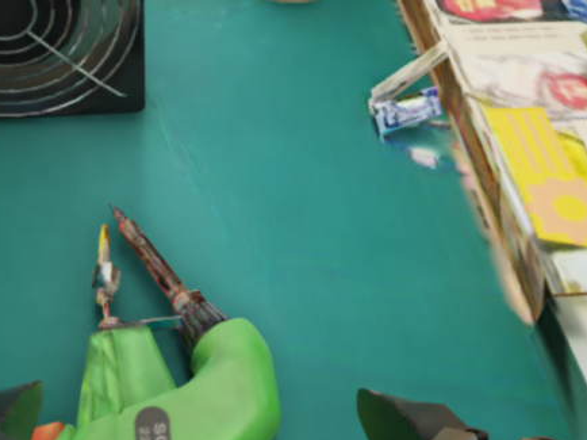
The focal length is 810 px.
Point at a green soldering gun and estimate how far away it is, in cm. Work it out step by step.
Position in the image: (233, 423)
Edge pixels: (89, 339), (278, 401)
Size in the image = sqrt((278 - 89)**2 + (401 - 339)**2) = 199 px
Physical size ~ 7.0 cm
Depth = focal length * physical size / size in the image = 810 * 7.0 / 199 = 28.5 cm
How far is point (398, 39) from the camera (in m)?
0.434
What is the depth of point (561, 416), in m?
0.298
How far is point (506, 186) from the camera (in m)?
0.335
